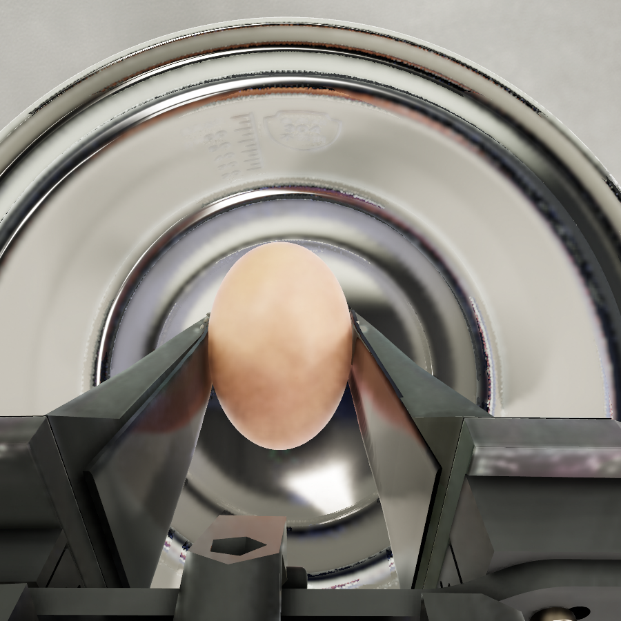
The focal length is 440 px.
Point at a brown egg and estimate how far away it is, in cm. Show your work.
Pixel: (274, 300)
Edges: (280, 242), (280, 449)
Apparent size = 449 − 242 = 207 px
True size ≈ 5.6 cm
Distance from the camera = focal length × true size / apparent size = 440 × 5.6 / 207 = 11.9 cm
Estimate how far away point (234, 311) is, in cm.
11.4
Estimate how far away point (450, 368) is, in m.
0.212
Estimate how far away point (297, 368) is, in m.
0.110
